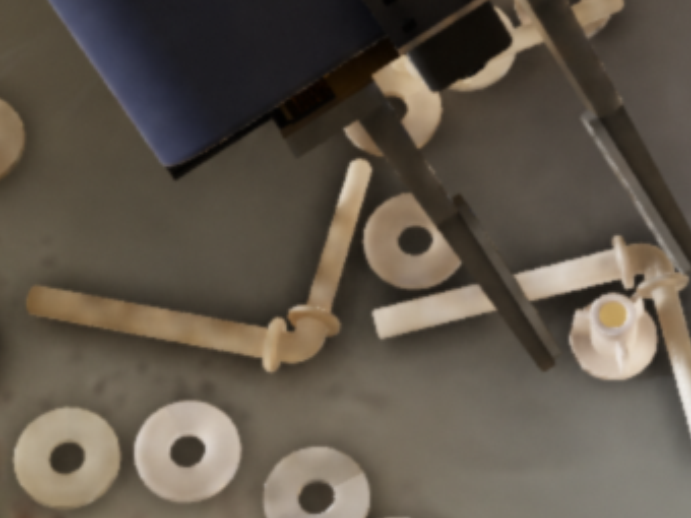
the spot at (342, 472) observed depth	0.867m.
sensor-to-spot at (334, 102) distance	0.819m.
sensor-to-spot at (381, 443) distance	0.873m.
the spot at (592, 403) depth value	0.873m.
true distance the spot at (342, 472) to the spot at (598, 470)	0.069m.
